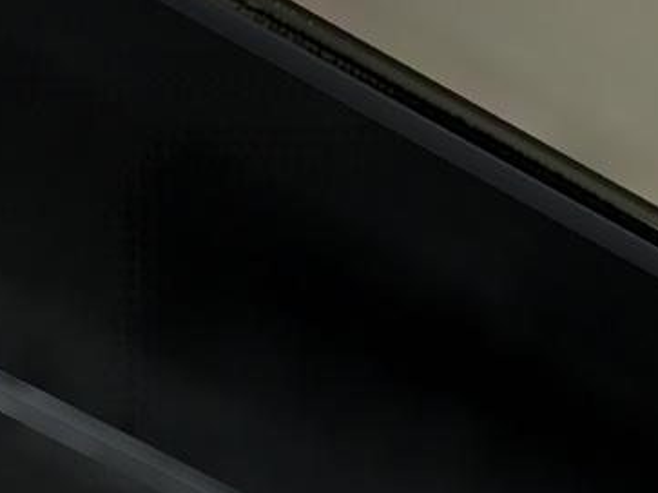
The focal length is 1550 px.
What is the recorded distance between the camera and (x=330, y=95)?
0.081 meters

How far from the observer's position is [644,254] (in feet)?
0.265

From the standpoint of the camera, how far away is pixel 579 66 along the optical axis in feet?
0.281

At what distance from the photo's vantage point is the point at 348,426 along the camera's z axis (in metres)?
0.086

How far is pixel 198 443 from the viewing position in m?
0.088

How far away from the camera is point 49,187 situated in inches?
3.35

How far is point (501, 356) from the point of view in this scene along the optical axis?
0.084 m

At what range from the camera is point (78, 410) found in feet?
0.291

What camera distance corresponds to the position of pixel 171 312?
0.086 meters
